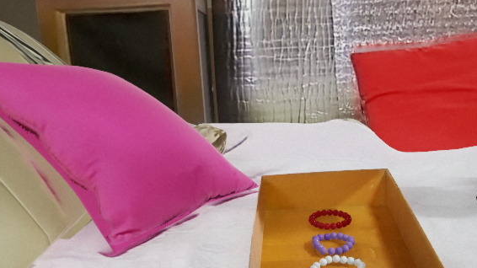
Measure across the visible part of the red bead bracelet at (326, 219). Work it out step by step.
Physical span ≈ 6.4 cm
Edges: (308, 219), (351, 219)
Span in pixels = 351 - 308 = 43 px
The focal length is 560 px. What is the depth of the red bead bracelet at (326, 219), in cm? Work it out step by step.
Depth = focal length × physical span / span in pixels = 560 × 6.4 / 43 = 83.3 cm
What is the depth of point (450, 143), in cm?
147.3
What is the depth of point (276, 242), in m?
0.80
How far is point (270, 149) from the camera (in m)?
1.26
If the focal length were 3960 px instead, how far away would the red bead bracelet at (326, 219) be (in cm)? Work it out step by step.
Depth = focal length × physical span / span in pixels = 3960 × 6.4 / 43 = 589.4 cm
